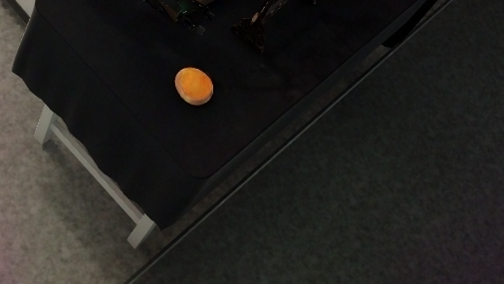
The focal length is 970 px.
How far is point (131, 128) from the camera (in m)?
2.45
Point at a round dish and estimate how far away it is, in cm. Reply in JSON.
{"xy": [189, 80], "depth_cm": 249.0}
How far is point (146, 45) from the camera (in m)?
2.51
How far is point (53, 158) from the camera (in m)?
3.10
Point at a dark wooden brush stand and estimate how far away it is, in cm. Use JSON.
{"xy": [254, 28], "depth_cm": 253.1}
